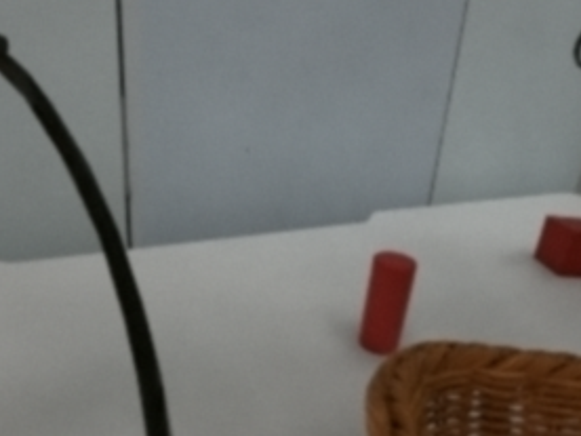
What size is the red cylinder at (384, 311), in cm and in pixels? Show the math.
Real size ≈ 6.3 cm
Endpoints: (376, 353), (396, 252)
Apparent size = √((396 - 376)² + (353 - 252)²) = 103 px
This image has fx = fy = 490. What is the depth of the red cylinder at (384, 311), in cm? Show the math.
Distance = focal length · real size / apparent size = 490 · 6.3 / 103 = 30.0 cm
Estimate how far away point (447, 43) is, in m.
0.562
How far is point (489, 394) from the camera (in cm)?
19.4
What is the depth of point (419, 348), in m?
0.193
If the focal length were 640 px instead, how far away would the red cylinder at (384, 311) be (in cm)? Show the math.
Distance = focal length · real size / apparent size = 640 · 6.3 / 103 = 39.1 cm
